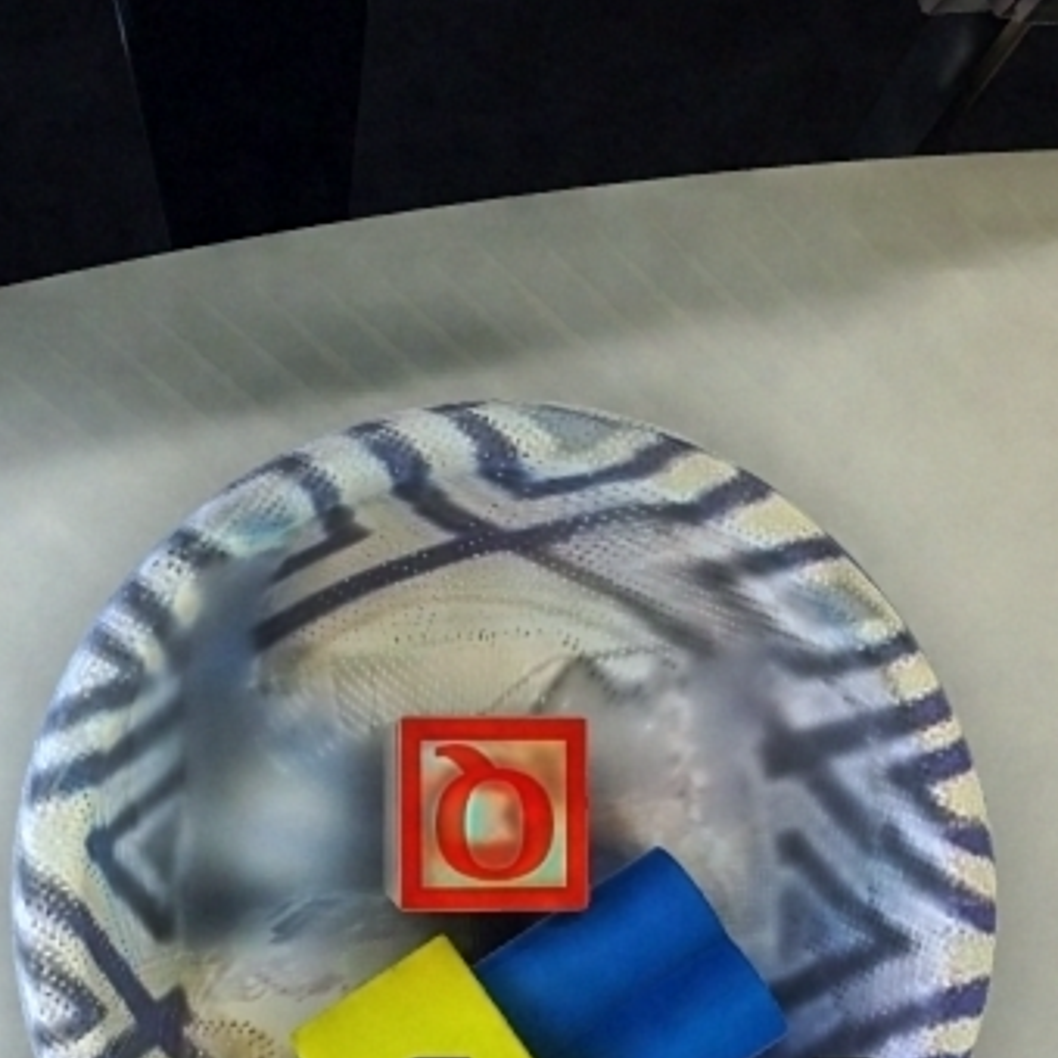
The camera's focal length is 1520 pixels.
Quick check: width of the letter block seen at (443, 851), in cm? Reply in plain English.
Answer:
About 3.4 cm across.
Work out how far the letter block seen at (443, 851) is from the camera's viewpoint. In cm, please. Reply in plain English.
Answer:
Depth: 23.6 cm.
